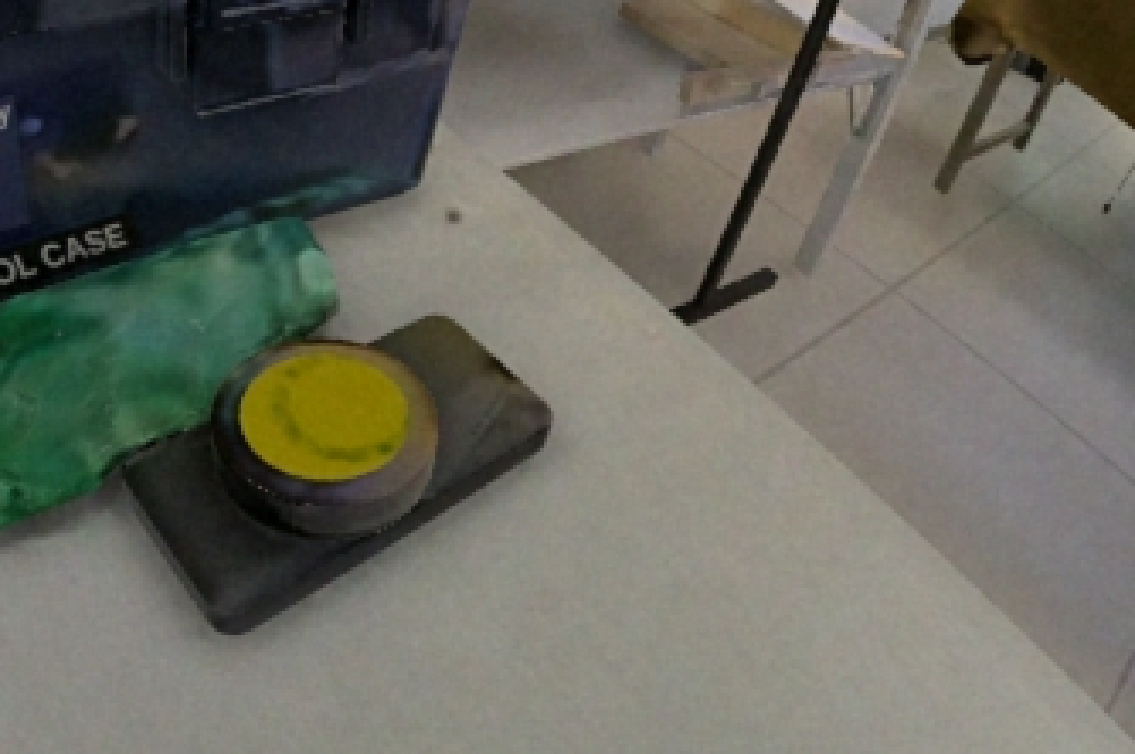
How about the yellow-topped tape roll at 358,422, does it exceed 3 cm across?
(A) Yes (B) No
A
